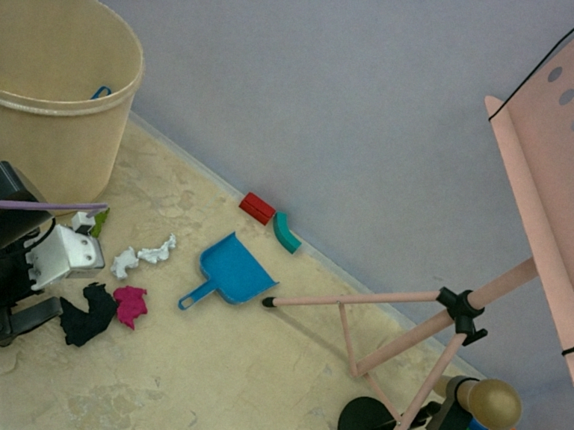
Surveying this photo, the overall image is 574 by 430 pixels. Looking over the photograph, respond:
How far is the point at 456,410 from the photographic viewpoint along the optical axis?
52.9 centimetres

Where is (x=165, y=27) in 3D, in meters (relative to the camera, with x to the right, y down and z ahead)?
(-0.203, -0.313, 0.761)

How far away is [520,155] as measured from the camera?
0.502 metres

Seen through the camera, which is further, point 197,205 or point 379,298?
point 197,205

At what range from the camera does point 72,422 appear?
54.8 cm

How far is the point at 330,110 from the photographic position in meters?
0.708

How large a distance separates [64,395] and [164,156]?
1.444ft

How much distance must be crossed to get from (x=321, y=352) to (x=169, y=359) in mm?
250

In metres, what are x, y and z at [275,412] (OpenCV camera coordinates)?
(-0.017, 0.287, 0.660)

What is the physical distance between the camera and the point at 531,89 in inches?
20.98

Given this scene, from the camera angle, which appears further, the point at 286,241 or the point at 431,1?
the point at 286,241

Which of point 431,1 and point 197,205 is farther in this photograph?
point 197,205

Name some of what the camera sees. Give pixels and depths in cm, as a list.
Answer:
- pink crumpled scrap [134, 296]: 65.0 cm
- blue dustpan [218, 269]: 75.4 cm
- black scrap [96, 297]: 63.5 cm
- teal curved toy block [285, 241]: 83.2 cm
- red toy block [249, 201]: 83.8 cm
- pink tripod stand [519, 121]: 53.3 cm

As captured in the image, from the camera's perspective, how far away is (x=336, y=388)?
72.4 cm

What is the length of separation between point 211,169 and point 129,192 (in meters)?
0.179

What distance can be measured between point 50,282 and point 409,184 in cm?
51.8

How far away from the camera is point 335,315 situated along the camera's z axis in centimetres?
80.6

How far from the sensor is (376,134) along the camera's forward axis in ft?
2.281
